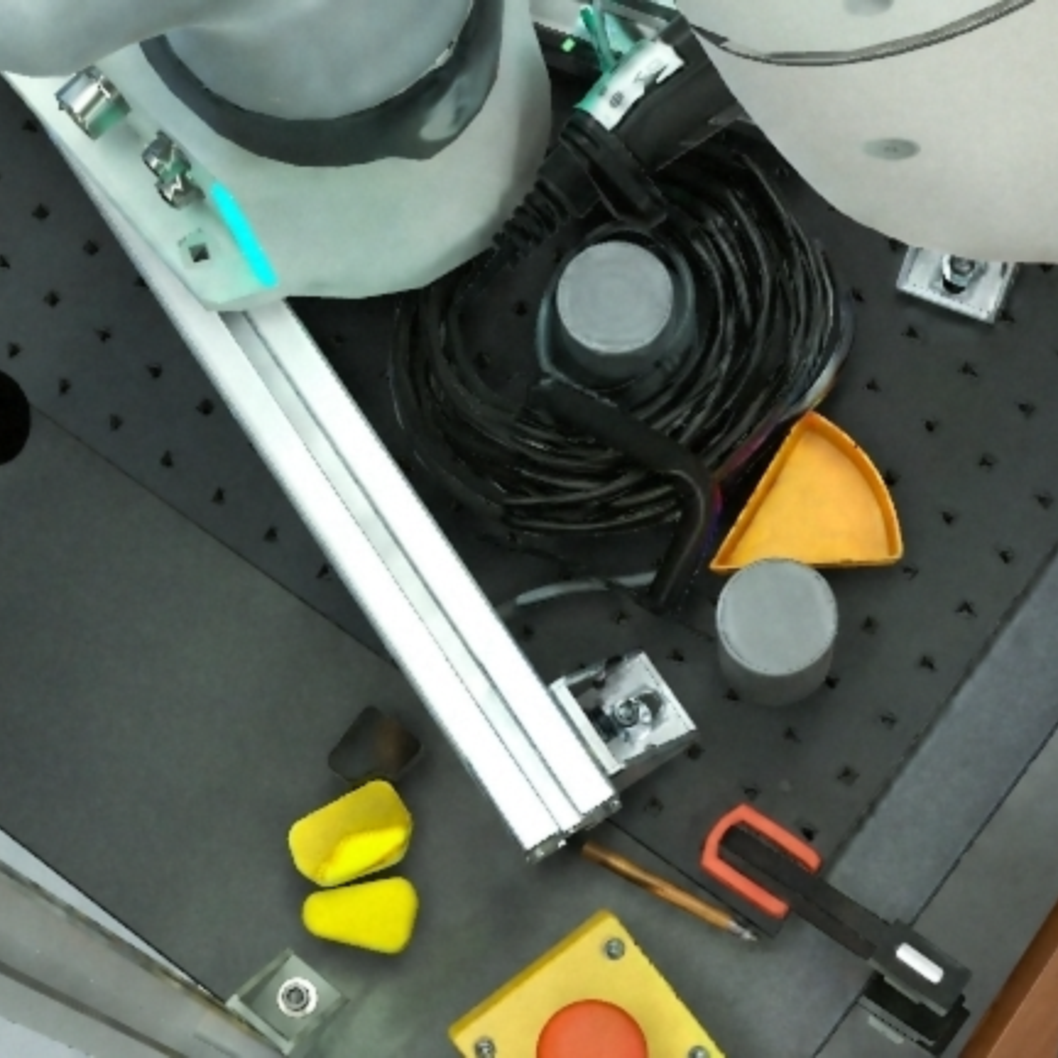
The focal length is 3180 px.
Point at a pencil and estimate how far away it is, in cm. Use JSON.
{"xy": [691, 907], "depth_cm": 116.2}
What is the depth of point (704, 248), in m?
1.178
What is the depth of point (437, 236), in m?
1.149
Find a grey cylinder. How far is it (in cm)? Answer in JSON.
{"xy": [797, 642], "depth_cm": 111.3}
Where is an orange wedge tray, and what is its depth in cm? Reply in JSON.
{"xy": [811, 515], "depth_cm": 118.0}
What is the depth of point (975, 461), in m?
1.184
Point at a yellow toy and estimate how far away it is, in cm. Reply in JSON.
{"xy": [378, 919], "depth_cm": 116.6}
